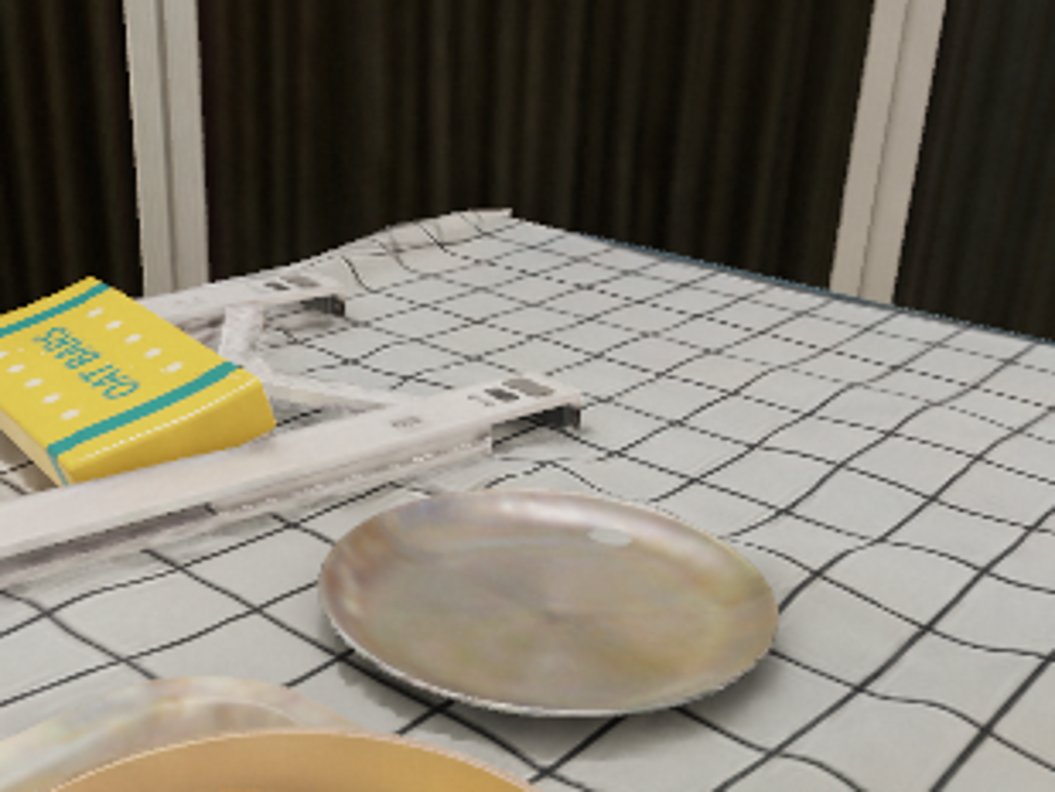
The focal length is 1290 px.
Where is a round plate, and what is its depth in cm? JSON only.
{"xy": [582, 619], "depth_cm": 39.2}
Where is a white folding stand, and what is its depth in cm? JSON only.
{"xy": [97, 527], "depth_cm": 41.0}
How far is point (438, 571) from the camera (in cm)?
41.6
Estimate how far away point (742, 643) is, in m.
0.38
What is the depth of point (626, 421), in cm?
55.4
